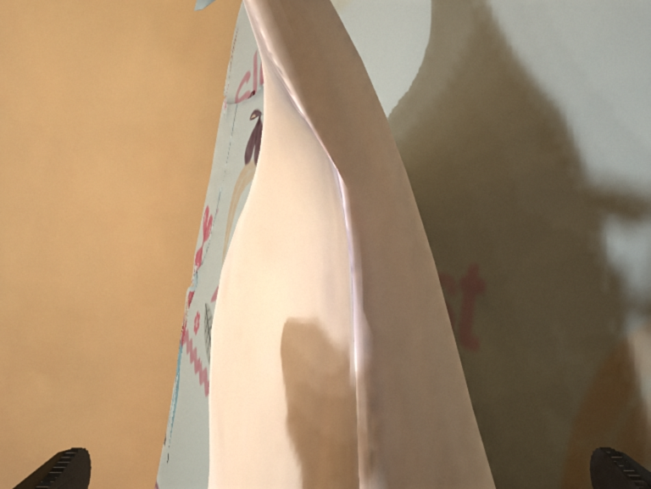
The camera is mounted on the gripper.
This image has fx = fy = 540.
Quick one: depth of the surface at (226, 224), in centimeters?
70 centimeters from the camera.
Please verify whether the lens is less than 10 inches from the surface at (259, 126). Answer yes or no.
No.
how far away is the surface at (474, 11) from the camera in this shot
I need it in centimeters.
Maybe 29 centimeters.
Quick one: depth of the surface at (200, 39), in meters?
About 1.06 meters from the camera.
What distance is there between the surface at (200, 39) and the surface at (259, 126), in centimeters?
About 54 centimeters apart.
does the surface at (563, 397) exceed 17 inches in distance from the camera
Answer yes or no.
No.
